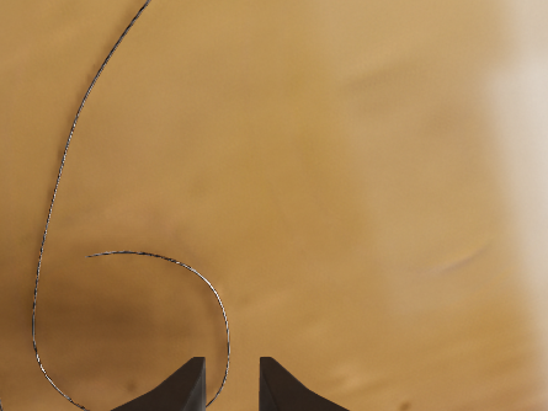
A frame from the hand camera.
what's the real distance pixel 522,7 to pixel 399,380
Answer in centimeters. Answer in JSON.
Answer:
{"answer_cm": 9.4}
Is pixel 399,380 located more distant from the camera compared to pixel 424,71? Answer in JSON.
Answer:
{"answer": true}
What's the depth of pixel 429,183 in this frame, in centimeters? Answer in JSON.
Answer:
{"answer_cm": 17.7}
Pixel 522,7 is how far from the camera, in centimeters? Answer in JSON.
Answer:
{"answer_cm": 16.4}
